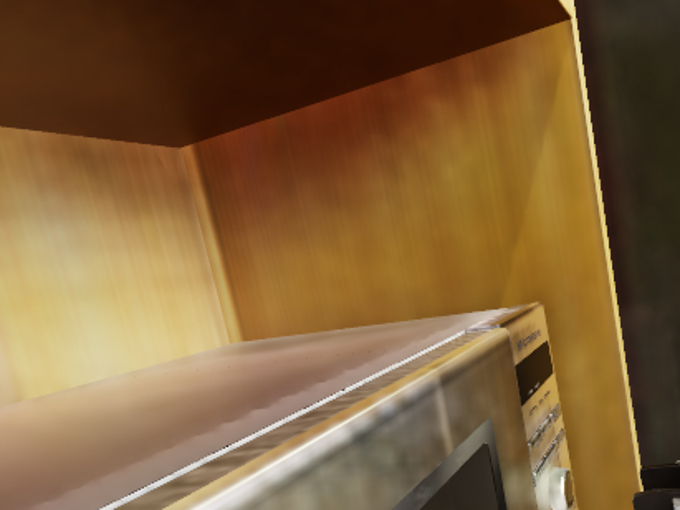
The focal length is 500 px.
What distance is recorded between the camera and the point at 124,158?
665 mm

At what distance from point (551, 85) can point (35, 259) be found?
48.6 centimetres

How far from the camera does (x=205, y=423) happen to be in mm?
247

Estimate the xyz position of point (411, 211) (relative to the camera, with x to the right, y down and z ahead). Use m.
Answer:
(0.084, -0.041, 0.508)

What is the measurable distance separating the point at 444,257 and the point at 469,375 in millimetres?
238

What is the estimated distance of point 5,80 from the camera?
1.604 ft

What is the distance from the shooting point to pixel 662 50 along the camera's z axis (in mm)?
365

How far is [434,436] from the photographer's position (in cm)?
22.8

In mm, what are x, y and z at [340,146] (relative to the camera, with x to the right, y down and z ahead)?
(21, -106, 559)

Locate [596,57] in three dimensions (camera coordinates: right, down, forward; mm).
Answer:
(228, -175, 403)

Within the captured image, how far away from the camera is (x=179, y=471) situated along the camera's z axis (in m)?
0.18

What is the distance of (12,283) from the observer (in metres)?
0.57

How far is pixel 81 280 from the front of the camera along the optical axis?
0.61m

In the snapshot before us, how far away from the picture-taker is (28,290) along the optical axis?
580 millimetres
